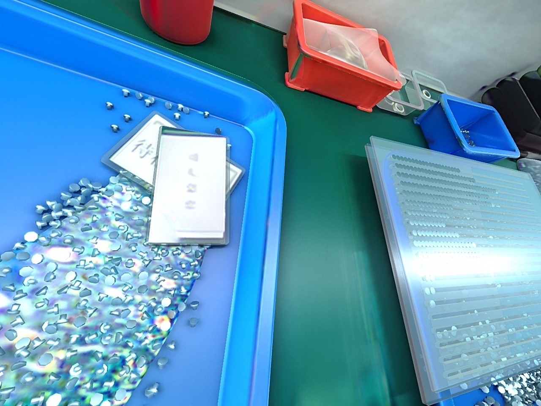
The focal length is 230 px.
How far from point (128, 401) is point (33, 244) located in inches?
4.45

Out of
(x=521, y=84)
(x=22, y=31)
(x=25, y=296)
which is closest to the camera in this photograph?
(x=25, y=296)

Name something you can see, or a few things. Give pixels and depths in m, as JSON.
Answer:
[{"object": "small blue bin", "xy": [481, 129], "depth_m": 0.392}, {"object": "white label card", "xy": [195, 183], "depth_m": 0.186}, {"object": "clear frosted plate", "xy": [481, 220], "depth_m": 0.271}, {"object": "red plastic crate", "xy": [363, 82], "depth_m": 0.287}, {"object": "clear grooved sorting plate", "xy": [408, 319], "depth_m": 0.190}]

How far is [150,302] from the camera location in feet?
0.499

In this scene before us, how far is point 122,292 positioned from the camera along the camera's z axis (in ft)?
0.490

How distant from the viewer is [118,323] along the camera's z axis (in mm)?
144

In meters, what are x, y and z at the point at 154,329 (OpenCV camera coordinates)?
(-0.076, 0.083, 0.150)

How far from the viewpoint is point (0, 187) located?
149 mm

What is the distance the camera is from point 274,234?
0.175 m

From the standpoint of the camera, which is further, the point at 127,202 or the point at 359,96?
the point at 359,96

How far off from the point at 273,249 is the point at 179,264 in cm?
7.0

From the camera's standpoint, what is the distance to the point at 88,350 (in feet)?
0.441

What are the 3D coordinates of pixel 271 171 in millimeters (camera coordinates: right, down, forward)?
(1, -26, 196)

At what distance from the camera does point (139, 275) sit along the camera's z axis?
15.4 centimetres

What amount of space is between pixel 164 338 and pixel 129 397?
0.034 metres

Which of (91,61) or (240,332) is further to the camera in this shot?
(91,61)

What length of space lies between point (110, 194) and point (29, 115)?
0.281 ft

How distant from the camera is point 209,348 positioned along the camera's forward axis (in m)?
0.161
